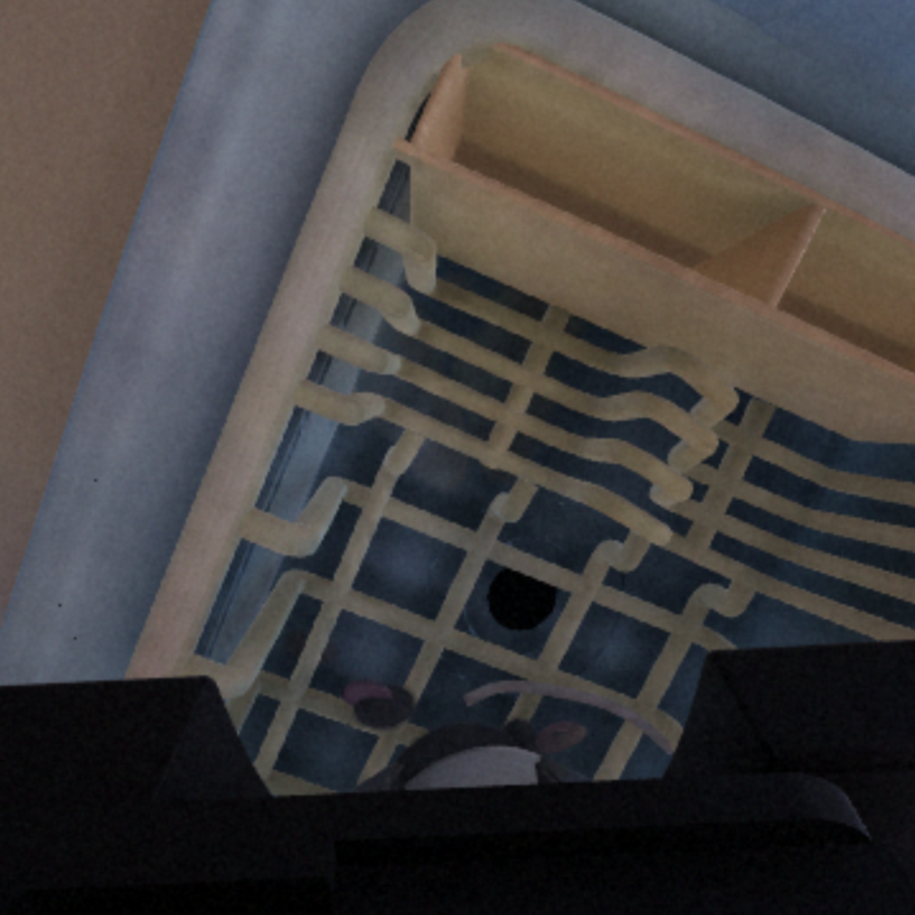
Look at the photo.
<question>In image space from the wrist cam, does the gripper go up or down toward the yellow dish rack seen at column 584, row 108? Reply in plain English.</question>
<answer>Up, as the camera sees it.</answer>
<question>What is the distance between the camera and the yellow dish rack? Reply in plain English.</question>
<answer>Estimated at 10.6 centimeters.</answer>
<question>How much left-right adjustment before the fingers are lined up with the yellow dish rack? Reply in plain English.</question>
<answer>For the yellow dish rack: 1.6 centimeters right.</answer>
